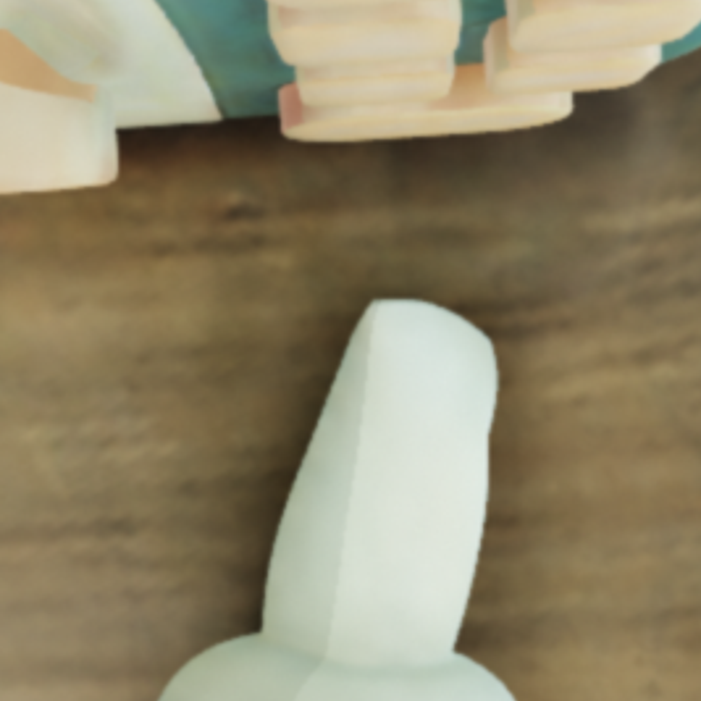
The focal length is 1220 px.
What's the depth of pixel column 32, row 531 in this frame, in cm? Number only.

18.0

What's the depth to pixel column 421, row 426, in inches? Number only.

6.0

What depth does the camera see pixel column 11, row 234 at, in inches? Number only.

7.0

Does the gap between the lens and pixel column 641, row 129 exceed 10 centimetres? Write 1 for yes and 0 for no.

1

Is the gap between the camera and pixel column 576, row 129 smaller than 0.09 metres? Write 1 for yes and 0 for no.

0

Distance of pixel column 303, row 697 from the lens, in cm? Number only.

14.3

